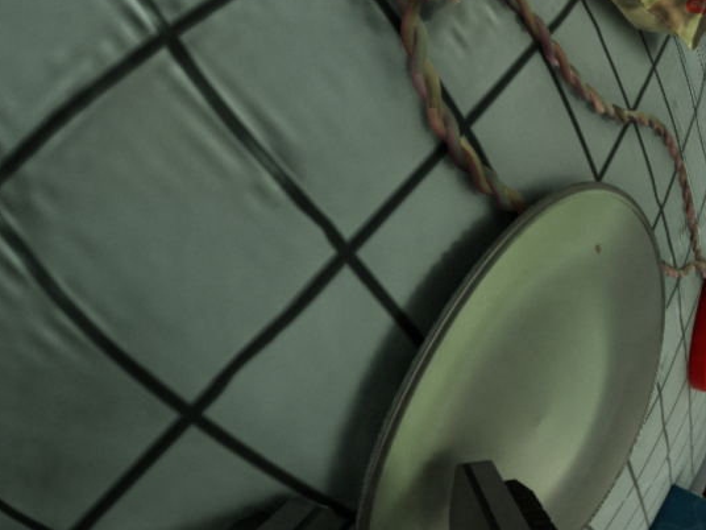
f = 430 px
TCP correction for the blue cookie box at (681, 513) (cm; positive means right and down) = [+24.3, +17.1]
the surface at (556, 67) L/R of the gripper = right
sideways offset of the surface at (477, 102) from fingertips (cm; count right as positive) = +1.9
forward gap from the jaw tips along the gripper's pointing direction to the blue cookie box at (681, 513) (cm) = 12.0
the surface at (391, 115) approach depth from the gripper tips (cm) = 0.8
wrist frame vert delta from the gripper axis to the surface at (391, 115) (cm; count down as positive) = -7.9
